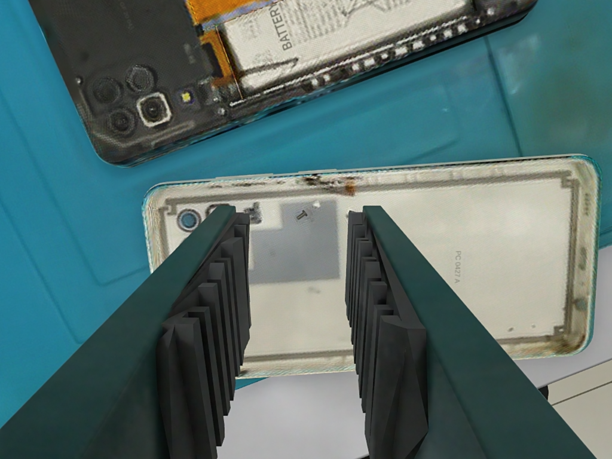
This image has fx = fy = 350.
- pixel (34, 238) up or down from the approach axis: Down
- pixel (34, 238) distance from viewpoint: 5.5 inches
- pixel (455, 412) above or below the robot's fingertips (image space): Below
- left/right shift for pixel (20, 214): Left: 4.3 inches
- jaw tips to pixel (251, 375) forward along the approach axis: 1.3 inches
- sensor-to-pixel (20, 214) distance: 5.4 inches
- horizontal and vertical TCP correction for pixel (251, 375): Left: 0.8 inches and down: 2.7 inches
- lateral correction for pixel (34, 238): Left
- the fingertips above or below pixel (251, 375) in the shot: Above
